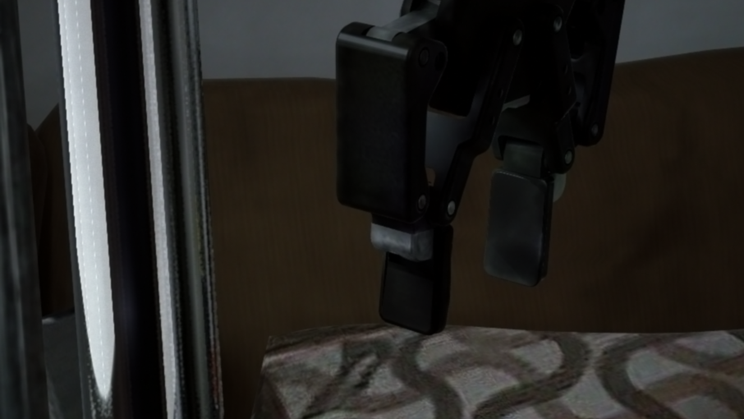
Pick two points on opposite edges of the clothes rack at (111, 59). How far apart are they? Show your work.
True size: about 2.5 cm
Opposite edges: (71, 270), (214, 261)
Size in pixels = sqrt((214 - 71)^2 + (270 - 261)^2) = 143 px
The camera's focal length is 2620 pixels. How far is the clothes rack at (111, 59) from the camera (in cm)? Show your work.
Depth = focal length * true size / size in pixels = 2620 * 2.5 / 143 = 45.8 cm
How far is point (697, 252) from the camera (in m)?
2.203
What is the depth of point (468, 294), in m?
2.161
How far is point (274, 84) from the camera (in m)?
2.188
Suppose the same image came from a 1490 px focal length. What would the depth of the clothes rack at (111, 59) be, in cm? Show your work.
Depth = focal length * true size / size in pixels = 1490 * 2.5 / 143 = 26.0 cm
